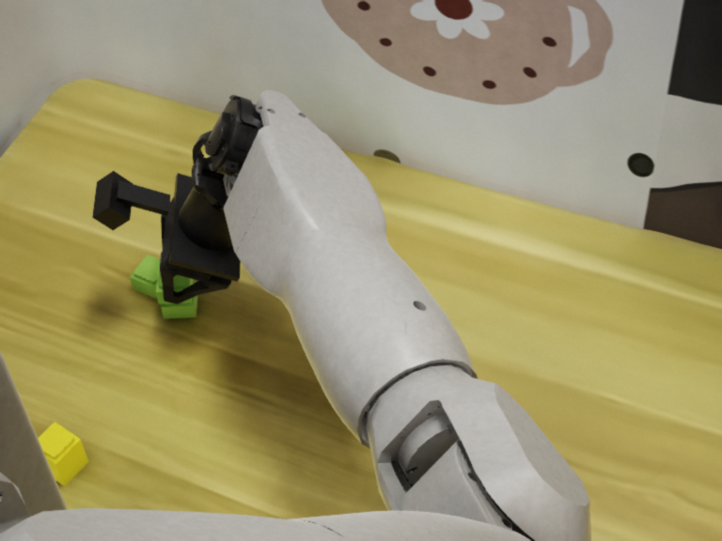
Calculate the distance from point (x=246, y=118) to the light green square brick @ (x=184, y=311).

1 ft

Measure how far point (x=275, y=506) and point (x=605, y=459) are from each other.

1 ft

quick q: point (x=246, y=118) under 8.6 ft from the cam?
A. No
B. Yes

B. Yes

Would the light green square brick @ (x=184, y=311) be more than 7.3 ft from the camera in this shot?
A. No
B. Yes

A. No

